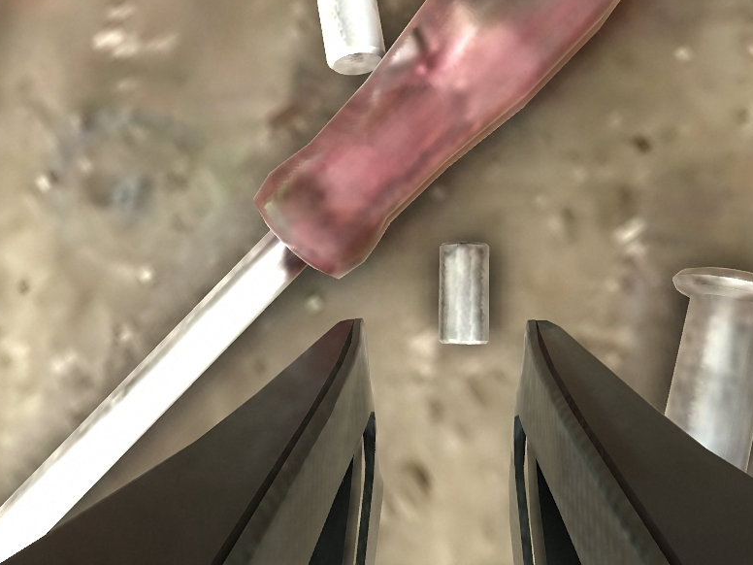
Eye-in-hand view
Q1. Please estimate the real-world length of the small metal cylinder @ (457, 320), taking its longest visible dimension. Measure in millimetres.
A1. 19 mm

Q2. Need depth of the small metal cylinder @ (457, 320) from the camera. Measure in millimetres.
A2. 117 mm

